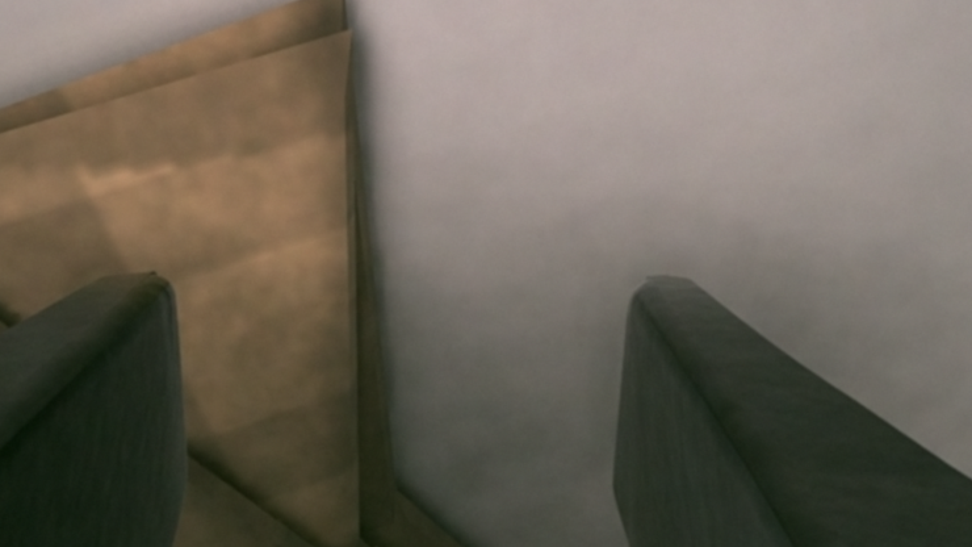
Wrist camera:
> What is the depth value of point (863, 138)?
15.1 centimeters
> Vertically, in the tool's frame, how far is it from the tool tip's line to point (863, 138)?
Up by 0.4 centimeters
> Is point (863, 138) sitting left or right of the fingertips?
Right
